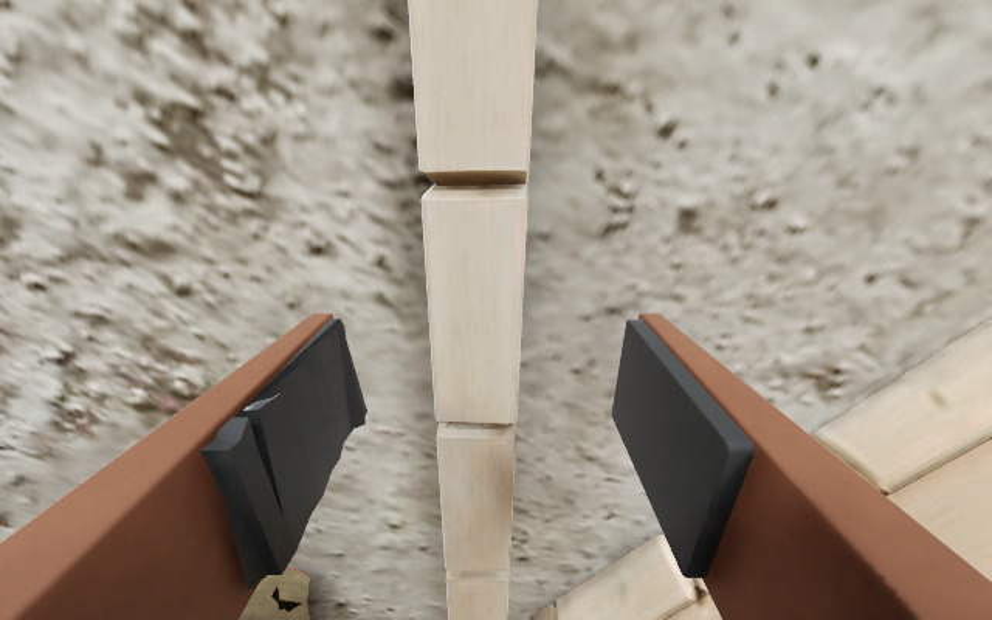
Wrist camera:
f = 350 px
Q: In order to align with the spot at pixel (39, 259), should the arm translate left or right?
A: Left
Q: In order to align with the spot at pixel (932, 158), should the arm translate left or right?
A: Right
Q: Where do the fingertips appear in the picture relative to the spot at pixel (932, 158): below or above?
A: Below
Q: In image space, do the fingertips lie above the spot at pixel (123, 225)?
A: No
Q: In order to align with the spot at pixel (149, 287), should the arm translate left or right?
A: Left
